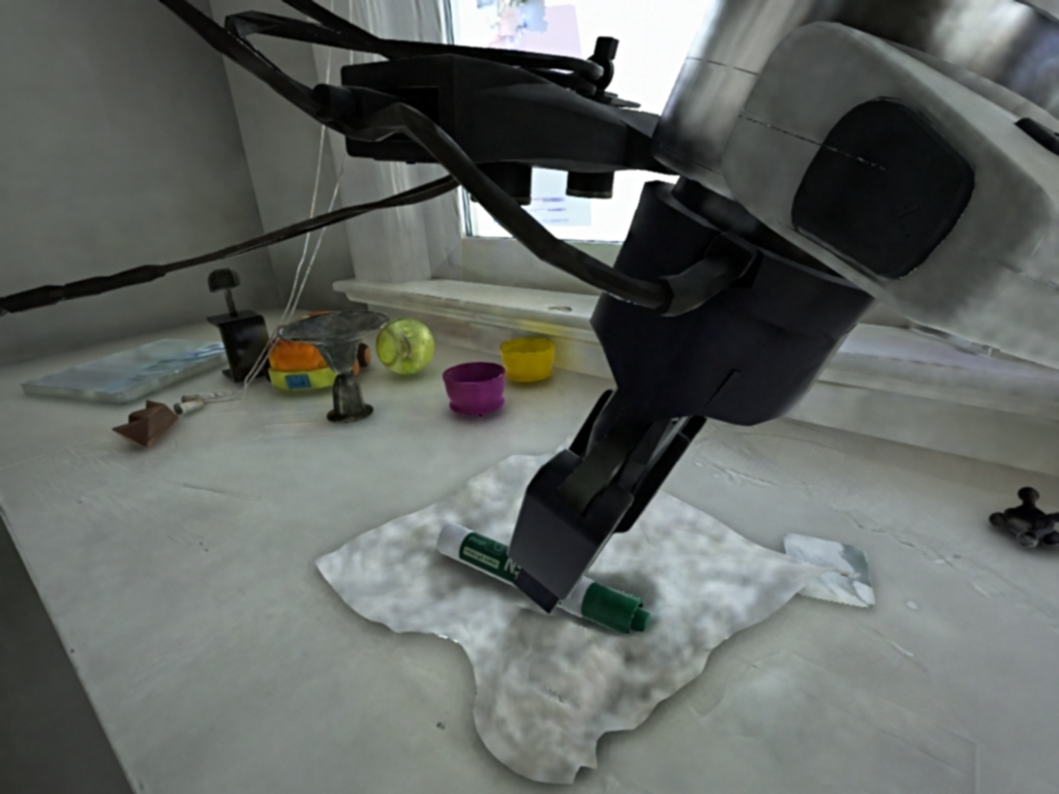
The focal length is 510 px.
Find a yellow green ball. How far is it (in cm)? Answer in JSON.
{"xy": [409, 346], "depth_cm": 54.9}
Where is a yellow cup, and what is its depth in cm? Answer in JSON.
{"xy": [537, 356], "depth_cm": 52.0}
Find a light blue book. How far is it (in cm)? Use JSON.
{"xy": [143, 366], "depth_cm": 61.2}
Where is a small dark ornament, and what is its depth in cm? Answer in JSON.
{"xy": [1025, 519], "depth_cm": 28.1}
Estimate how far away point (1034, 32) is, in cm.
9.0
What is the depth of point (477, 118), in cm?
11.8
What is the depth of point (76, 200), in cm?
72.5
